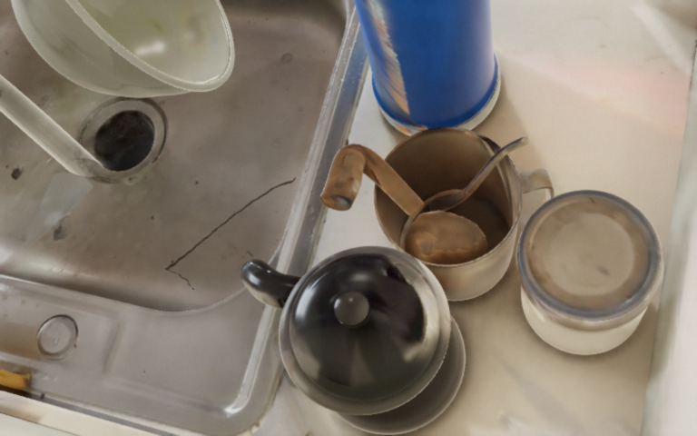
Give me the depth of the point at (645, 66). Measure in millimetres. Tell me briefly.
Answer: 717 mm from the camera.
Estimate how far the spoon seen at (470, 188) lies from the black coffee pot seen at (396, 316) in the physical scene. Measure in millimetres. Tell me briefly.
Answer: They're about 156 mm apart.
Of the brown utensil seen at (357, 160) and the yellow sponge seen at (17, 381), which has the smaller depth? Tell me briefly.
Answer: The brown utensil is nearer.
